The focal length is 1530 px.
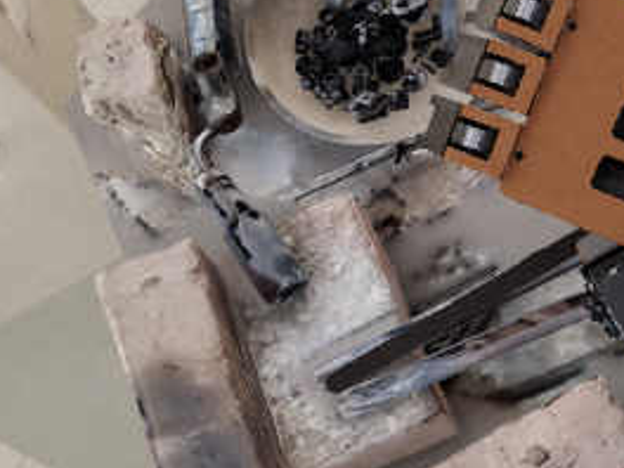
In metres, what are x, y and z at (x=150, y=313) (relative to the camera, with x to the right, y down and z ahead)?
(-0.108, 0.053, 1.025)

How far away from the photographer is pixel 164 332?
101.7cm

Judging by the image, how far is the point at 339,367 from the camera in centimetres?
100.4

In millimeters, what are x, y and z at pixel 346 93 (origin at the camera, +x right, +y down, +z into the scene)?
(26, -108, 1173)

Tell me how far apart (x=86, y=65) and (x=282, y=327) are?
0.805 ft

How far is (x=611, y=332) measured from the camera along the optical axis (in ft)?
2.764

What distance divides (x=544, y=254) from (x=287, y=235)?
192mm

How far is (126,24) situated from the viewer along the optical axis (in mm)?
1121

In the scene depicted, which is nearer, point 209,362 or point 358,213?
point 209,362

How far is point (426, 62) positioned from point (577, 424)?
349 mm

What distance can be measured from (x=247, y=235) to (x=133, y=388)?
0.130 m

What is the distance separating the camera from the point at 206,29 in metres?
1.163

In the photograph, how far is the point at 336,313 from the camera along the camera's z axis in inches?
40.89

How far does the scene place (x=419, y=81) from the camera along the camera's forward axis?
3.805 feet

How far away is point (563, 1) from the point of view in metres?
0.789

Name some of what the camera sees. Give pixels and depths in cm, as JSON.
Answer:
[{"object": "black flat blade", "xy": [433, 329], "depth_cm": 98.8}, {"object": "gas burner torch", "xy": [251, 235], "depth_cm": 104.5}]

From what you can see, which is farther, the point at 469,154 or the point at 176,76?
the point at 176,76
